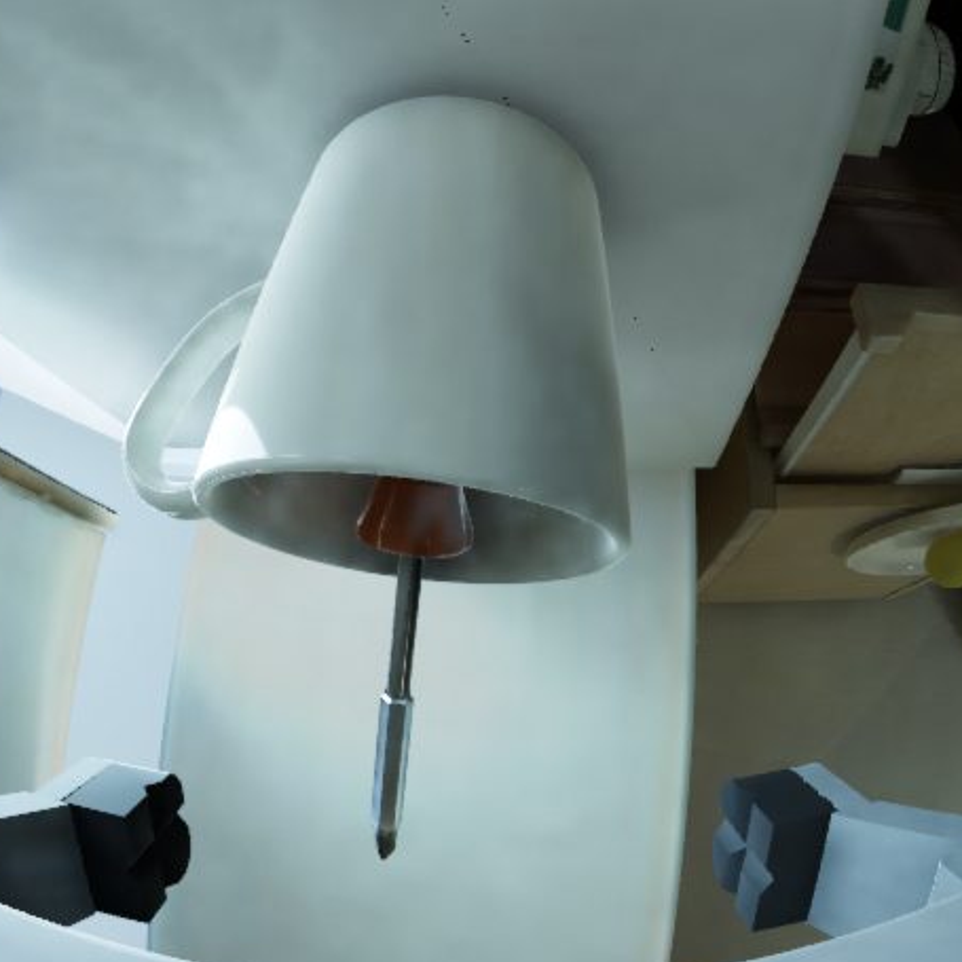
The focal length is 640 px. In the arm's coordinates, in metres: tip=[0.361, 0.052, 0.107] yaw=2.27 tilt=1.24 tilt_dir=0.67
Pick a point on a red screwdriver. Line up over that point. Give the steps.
Red screwdriver: at (400, 521)
Where the gripper would land: (483, 445)
Offset right in the picture ≈ -0.019 m
Offset up in the picture ≈ -0.052 m
Picture right, in the arm's axes = (cos(yaw), sin(yaw)) = (cos(2.27), sin(2.27)) = (-0.644, 0.765)
Picture up, in the arm's axes = (-sin(yaw), cos(yaw)) = (-0.765, -0.644)
Move = offset right × picture right + offset up × picture up = -0.019 × (-0.644, 0.765) + (-0.052) × (-0.765, -0.644) = (0.052, 0.019) m
Target = tip + move = (0.361, 0.052) + (0.052, 0.019) = (0.413, 0.071) m
Distance to move = √(0.052² + 0.019²) = 0.055 m
Lined up already (within 0.02 m)? 0.055 ≥ 0.02, so no
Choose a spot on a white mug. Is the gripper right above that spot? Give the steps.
White mug: at (430, 362)
Where the gripper would land: (483, 445)
Offset right in the picture ≈ -0.010 m
Offset up in the picture ≈ 0.006 m
Picture right, in the arm's axes = (cos(yaw), sin(yaw)) = (cos(2.27), sin(2.27)) = (-0.644, 0.765)
Picture up, in the arm's axes = (-sin(yaw), cos(yaw)) = (-0.765, -0.644)
Move = offset right × picture right + offset up × picture up = -0.010 × (-0.644, 0.765) + 0.006 × (-0.765, -0.644) = (0.002, -0.012) m
Target = tip + move = (0.361, 0.052) + (0.002, -0.012) = (0.363, 0.040) m
Distance to move = √(0.002² + (-0.012)²) = 0.012 m
Lined up (within 0.02 m)? 0.012 < 0.02, so yes
